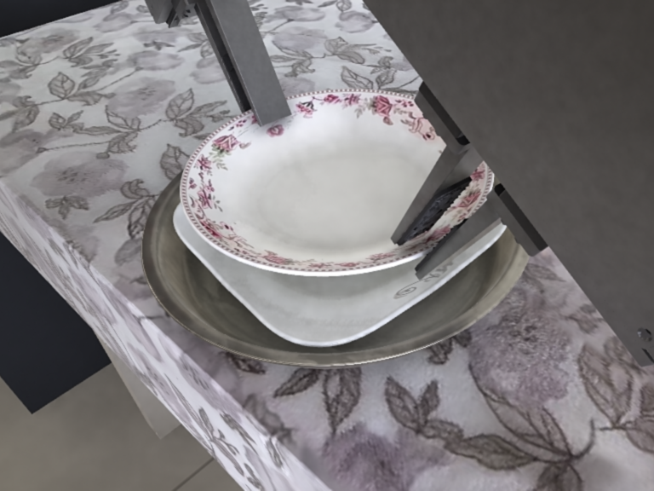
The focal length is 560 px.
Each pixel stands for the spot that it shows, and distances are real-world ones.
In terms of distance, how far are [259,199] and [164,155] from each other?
16.7 centimetres

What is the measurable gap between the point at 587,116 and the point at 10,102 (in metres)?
0.582

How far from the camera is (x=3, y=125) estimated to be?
0.536 meters

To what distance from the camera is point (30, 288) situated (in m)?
1.050

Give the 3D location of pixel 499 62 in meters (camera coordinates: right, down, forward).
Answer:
(0.049, -0.052, 0.156)

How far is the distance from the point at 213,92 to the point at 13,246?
2.068 feet

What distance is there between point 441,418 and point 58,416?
43.85 inches

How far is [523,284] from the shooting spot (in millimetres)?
330

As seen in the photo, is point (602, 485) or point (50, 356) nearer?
point (602, 485)

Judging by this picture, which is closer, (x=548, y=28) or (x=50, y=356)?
(x=548, y=28)

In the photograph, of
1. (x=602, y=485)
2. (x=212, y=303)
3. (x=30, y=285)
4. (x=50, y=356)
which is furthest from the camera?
(x=50, y=356)

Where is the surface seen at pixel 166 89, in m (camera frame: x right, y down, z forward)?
(-0.159, -0.154, 0.565)

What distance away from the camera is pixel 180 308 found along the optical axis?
296 mm

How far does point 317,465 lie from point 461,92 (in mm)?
180

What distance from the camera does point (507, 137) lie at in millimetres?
166

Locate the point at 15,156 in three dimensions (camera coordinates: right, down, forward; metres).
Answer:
(-0.263, -0.076, 0.492)

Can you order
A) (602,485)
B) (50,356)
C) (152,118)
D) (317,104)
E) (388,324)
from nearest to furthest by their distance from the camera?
(602,485) < (388,324) < (317,104) < (152,118) < (50,356)

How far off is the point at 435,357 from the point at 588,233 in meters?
0.157

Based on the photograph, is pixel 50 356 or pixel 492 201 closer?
pixel 492 201

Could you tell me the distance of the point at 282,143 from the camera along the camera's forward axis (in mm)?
377

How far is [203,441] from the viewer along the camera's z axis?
43.4cm

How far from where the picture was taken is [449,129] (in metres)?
0.193

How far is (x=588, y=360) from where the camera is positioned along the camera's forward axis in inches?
11.27
